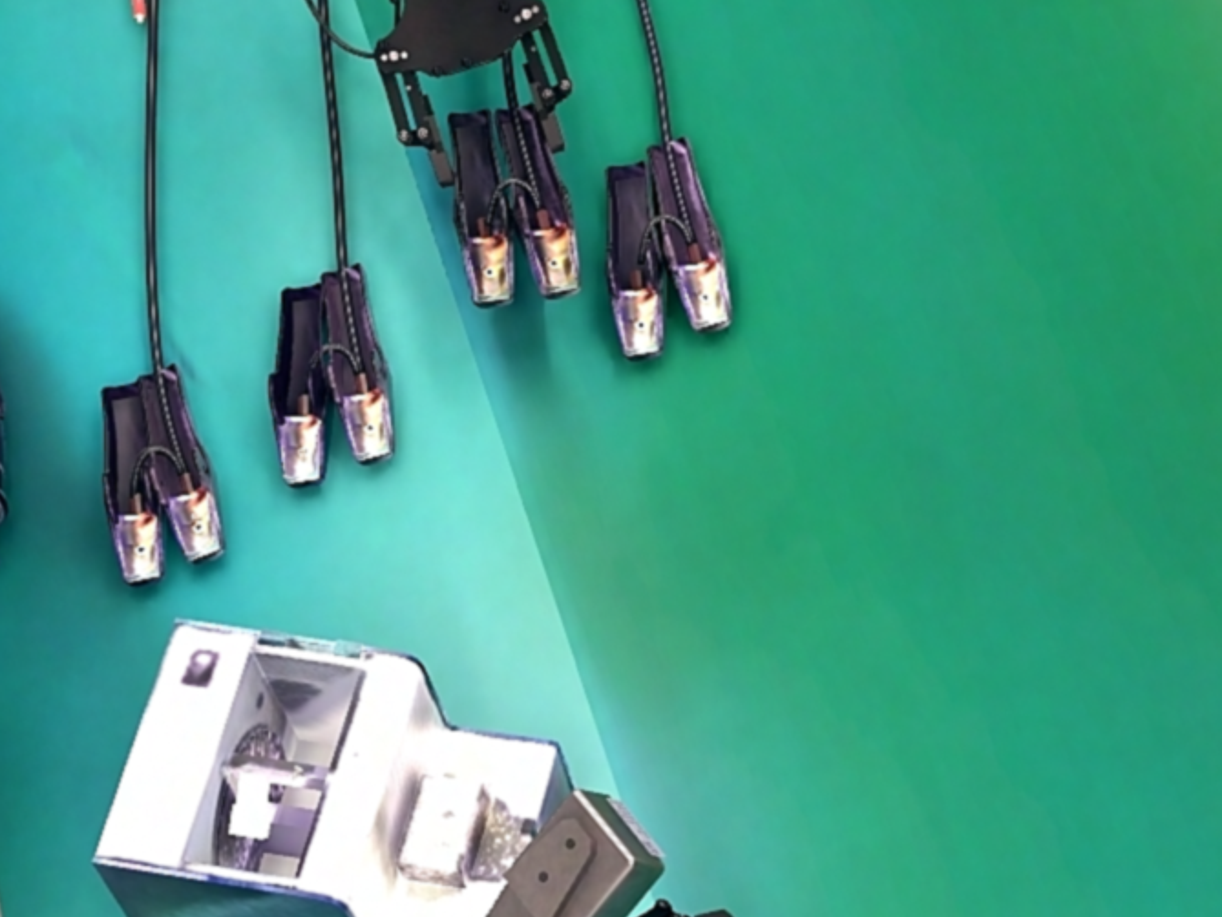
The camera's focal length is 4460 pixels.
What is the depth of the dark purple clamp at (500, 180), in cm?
225.2
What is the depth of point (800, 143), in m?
2.308
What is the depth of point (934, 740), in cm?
211.6
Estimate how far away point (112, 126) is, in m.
2.376
